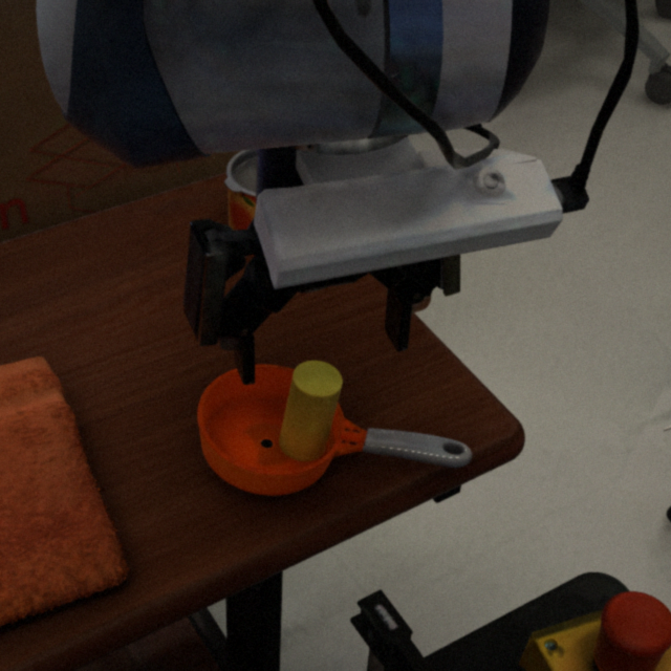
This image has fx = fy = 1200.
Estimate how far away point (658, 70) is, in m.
2.471
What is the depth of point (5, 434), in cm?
71.4
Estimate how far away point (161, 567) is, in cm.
68.1
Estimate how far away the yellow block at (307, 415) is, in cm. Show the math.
True size ≈ 6.5 cm
Edges: (297, 460), (321, 361)
Apparent size = √((321 − 297)² + (460 − 361)²) = 102 px
Distance = focal length × true size ÷ apparent size = 1200 × 6.5 ÷ 102 = 76.5 cm
